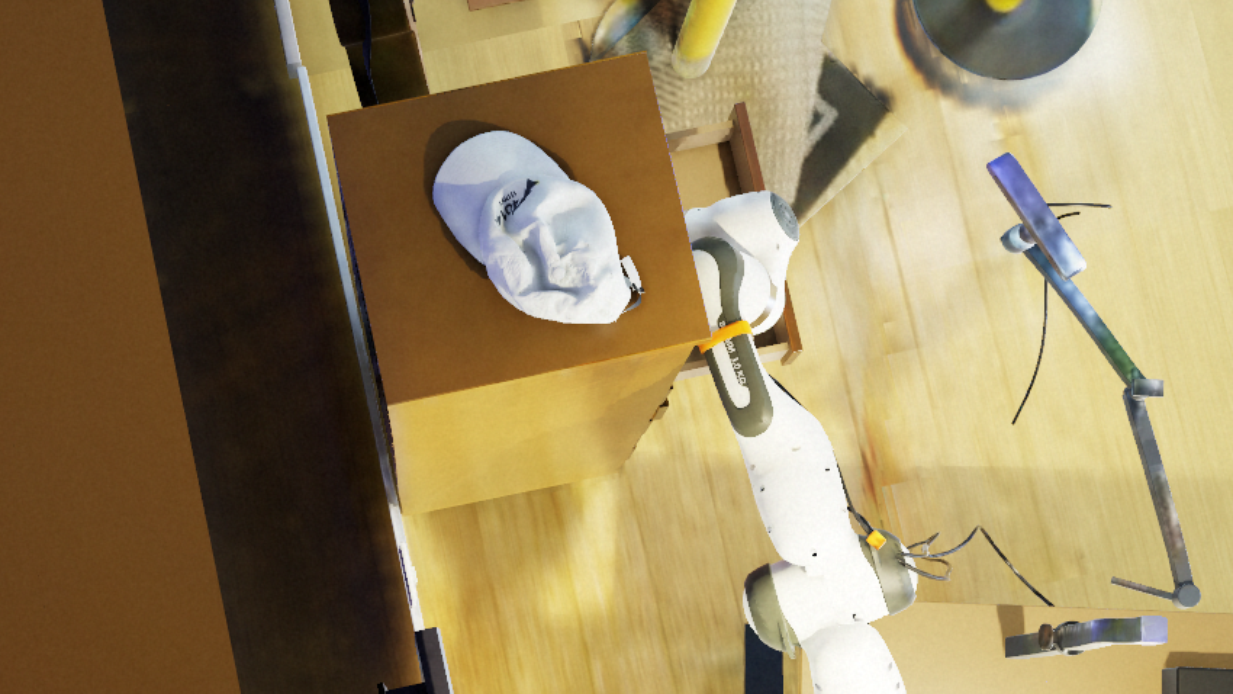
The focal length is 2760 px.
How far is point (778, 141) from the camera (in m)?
4.864
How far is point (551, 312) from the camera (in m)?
3.260
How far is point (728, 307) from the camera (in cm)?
342.4
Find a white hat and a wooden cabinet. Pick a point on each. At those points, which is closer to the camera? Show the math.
White hat: at (530, 206), depth ≈ 328.6 cm
Wooden cabinet: at (530, 421), depth ≈ 378.0 cm
Depths: 328.6 < 378.0
Closer: white hat
